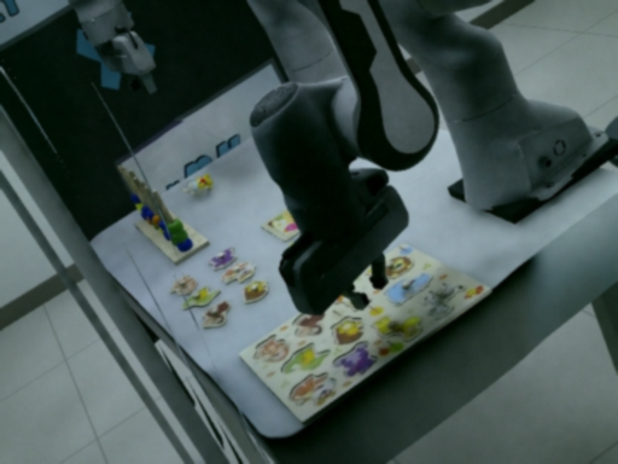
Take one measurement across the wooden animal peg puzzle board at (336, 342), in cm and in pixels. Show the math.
Physical size ≈ 29.3 cm
Edges: (270, 390), (447, 265)
Size in the image = √((447 − 270)² + (390 − 265)²) = 217 px
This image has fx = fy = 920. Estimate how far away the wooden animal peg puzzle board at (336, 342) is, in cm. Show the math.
Distance = focal length × physical size ÷ size in the image = 920 × 29.3 ÷ 217 = 124.2 cm
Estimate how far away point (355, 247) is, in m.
1.143
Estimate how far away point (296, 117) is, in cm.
104.2
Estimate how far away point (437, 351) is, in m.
1.162
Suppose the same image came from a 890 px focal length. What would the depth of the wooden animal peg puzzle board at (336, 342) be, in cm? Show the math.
Distance = focal length × physical size ÷ size in the image = 890 × 29.3 ÷ 217 = 120.2 cm
